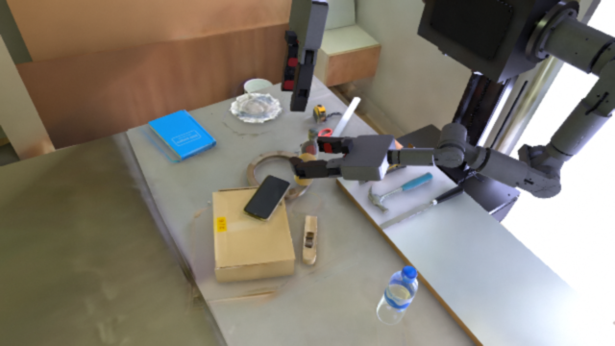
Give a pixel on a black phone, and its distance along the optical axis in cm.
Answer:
(274,194), 117.9 cm

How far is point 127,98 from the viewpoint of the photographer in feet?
7.245

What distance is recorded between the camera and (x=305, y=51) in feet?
3.372

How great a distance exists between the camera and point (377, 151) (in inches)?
44.04

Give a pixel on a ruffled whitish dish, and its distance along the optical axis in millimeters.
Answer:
(252, 103), 1601 millimeters

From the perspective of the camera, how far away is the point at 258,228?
1.101 metres

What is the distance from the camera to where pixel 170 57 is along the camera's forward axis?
2174 millimetres

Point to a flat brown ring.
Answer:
(254, 163)

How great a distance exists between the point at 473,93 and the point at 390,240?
737 millimetres

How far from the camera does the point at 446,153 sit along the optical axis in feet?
3.389

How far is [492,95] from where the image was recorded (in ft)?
4.865

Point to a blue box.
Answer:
[179, 127]

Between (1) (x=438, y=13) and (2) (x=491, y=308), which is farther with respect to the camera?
(1) (x=438, y=13)

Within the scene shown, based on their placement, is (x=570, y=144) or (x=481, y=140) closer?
(x=570, y=144)

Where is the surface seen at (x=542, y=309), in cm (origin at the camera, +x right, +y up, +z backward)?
(60.5, -35.3, -104.8)

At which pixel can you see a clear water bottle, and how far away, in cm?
(393, 295), 91.3 cm

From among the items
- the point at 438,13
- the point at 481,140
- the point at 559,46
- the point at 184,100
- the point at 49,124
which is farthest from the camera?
the point at 184,100

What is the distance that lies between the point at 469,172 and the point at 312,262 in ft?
2.860

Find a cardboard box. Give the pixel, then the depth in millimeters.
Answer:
[235, 249], 1048 millimeters

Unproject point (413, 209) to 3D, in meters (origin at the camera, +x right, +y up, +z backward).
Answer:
(0.325, -0.110, -1.246)

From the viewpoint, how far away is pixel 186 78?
229.9 centimetres

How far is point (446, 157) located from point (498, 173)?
0.142m

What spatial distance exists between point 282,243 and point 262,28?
1620 mm
